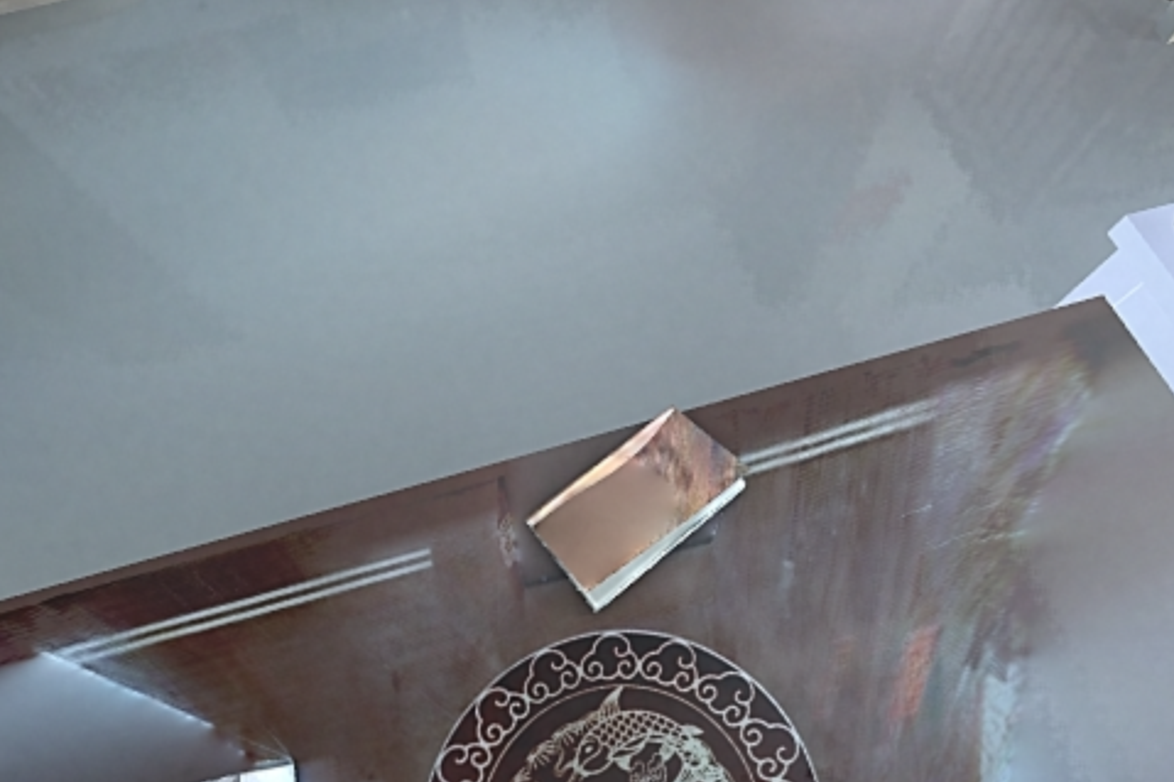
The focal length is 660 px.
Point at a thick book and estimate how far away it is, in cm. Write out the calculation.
Location: (660, 462)
Opposite edges: (560, 565), (715, 441)
Size in pixels = sqrt((715 - 560)**2 + (565 - 441)**2) = 198 px
Actual size ~ 21.6 cm
Depth = focal length * actual size / size in pixels = 660 * 21.6 / 198 = 72.0 cm
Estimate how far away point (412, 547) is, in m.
0.753
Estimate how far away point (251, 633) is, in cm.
72.8
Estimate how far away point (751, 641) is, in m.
0.687
